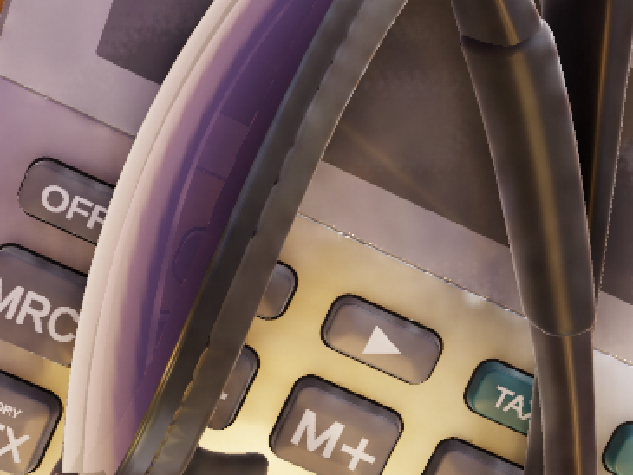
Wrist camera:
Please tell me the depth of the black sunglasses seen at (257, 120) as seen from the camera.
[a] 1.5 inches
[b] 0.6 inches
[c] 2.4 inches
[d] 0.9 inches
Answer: a
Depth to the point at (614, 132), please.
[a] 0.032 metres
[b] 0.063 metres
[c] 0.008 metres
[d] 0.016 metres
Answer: b
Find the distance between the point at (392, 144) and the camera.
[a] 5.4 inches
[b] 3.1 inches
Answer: b
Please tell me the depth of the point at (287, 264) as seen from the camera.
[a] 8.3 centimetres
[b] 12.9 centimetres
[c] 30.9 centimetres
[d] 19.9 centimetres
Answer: a
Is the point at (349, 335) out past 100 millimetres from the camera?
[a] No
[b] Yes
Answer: a
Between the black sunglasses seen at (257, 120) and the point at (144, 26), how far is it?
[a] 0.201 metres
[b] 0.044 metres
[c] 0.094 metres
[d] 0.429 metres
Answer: b
